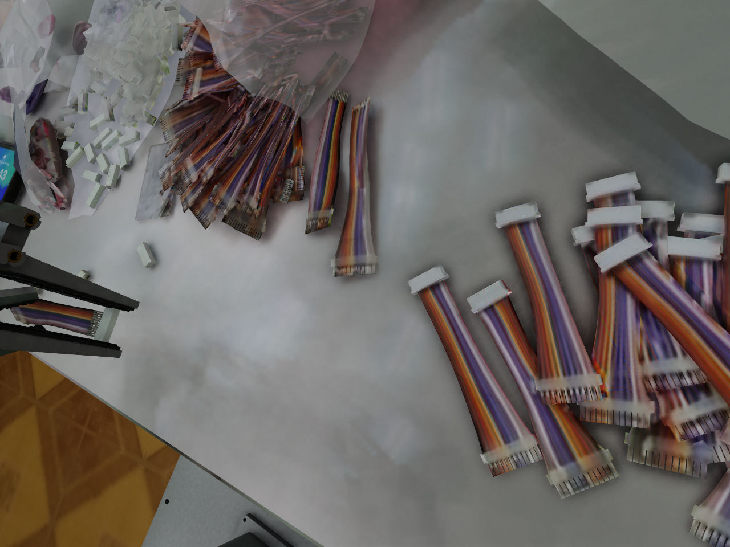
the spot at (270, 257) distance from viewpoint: 287 mm
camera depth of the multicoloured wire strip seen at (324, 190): 273 mm
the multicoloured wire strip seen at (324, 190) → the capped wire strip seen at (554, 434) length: 188 mm
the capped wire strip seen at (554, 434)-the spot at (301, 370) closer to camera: the capped wire strip seen at (554, 434)
